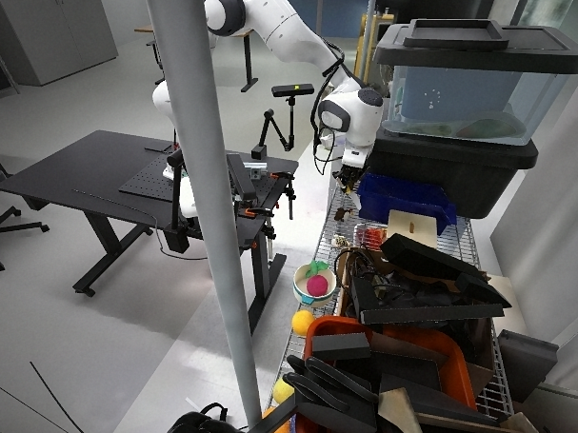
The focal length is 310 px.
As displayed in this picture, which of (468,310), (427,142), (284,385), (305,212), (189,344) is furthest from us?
(305,212)

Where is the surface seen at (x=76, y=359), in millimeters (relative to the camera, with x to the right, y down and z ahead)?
(-1053, 709, 1505)

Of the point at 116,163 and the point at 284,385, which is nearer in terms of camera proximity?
the point at 284,385

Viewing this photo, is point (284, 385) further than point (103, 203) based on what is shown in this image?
No

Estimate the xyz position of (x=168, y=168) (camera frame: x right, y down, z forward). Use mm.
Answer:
(-497, -194, 1263)

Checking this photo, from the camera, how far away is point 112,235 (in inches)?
73.46

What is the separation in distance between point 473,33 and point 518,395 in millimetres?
1199

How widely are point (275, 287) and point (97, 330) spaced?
3.224 ft

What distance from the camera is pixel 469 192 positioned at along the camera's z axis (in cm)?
112.3

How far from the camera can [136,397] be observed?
4.516ft

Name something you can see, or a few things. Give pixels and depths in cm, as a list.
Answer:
- dark lid (543, 42): 90.8 cm

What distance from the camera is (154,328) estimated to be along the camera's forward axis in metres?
1.635

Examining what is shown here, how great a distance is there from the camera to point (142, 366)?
1.481m

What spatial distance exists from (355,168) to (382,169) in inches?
10.26

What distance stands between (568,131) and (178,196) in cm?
184.9

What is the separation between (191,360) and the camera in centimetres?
150.7

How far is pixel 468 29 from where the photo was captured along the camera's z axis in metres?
1.074

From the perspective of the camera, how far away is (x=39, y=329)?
5.329 ft
